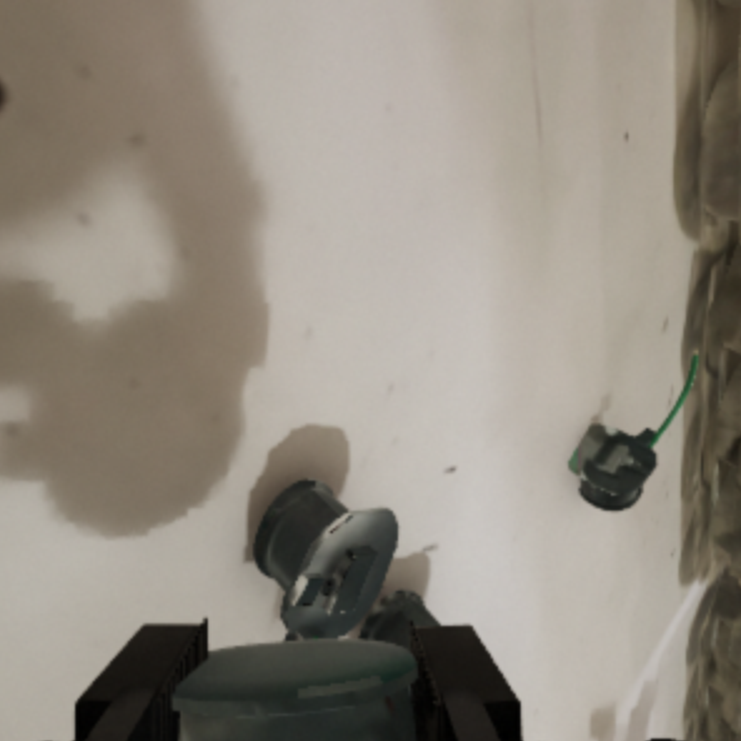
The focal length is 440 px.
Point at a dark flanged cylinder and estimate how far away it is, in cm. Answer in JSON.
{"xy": [316, 557], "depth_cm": 10.3}
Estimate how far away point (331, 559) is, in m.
0.106
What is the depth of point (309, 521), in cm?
11.3
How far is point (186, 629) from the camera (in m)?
0.060
